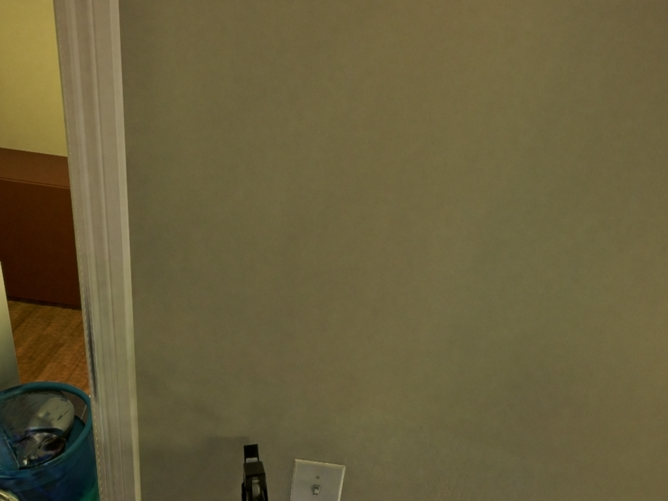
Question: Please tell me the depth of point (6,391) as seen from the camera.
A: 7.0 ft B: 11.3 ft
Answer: A

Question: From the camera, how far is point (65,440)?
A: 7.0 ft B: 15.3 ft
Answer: A

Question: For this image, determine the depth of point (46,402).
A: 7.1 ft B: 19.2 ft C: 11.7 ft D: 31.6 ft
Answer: A

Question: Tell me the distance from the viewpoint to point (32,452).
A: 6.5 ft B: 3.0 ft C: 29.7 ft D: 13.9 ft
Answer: A

